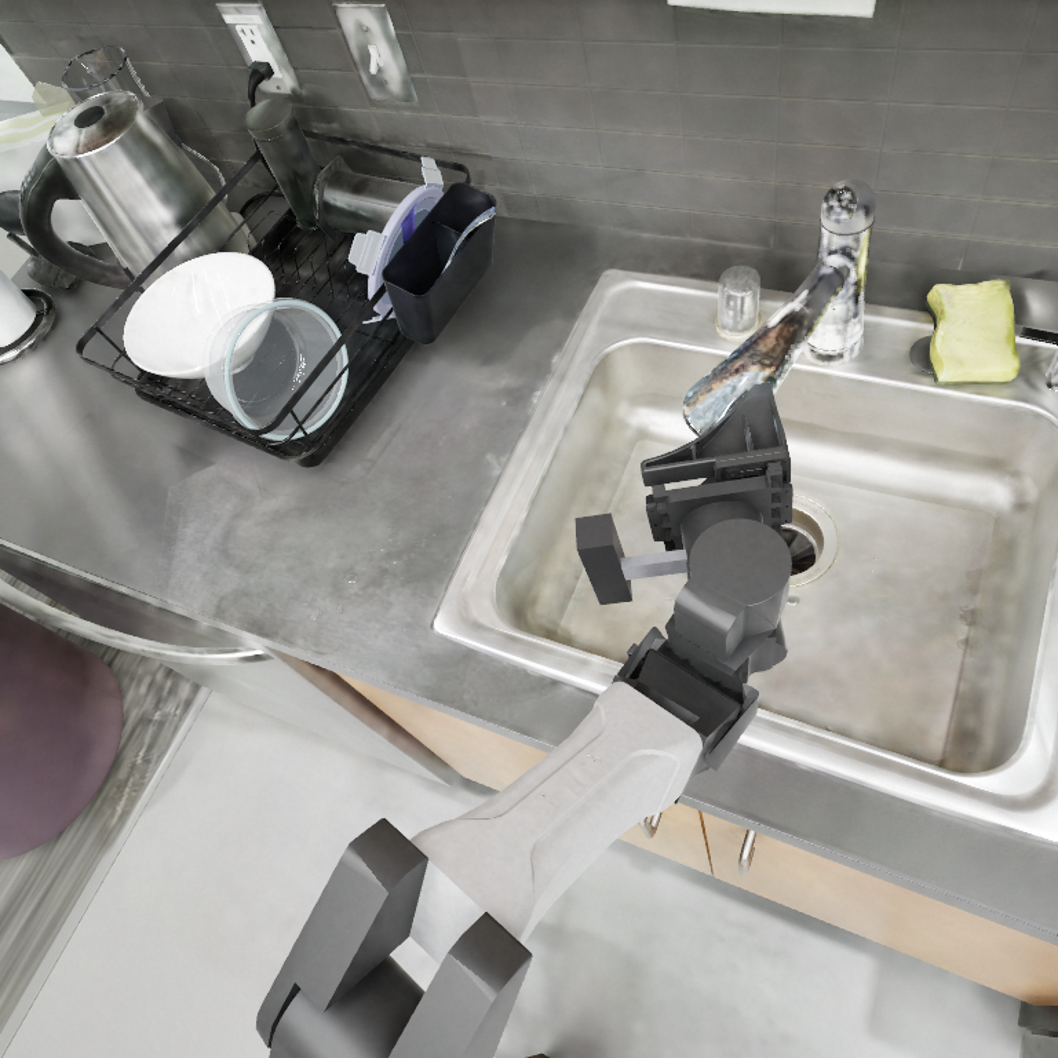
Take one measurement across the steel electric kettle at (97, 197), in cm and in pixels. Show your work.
True size: about 22.7 cm
Edges: (42, 256), (170, 121)
Apparent size = sqrt((170 - 42)^2 + (256 - 121)^2) = 186 px
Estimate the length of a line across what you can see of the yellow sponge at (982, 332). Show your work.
True size: about 7.5 cm
Edges: (931, 337), (1013, 330)
Apparent size = sqrt((1013 - 931)^2 + (337 - 330)^2) = 82 px
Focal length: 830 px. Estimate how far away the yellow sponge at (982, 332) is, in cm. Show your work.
Depth = focal length * true size / apparent size = 830 * 7.5 / 82 = 75.9 cm
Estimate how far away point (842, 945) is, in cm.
134.5
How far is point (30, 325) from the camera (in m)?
1.18
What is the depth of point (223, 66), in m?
1.03
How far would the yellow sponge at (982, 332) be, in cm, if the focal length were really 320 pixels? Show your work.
Depth = focal length * true size / apparent size = 320 * 7.5 / 82 = 29.3 cm
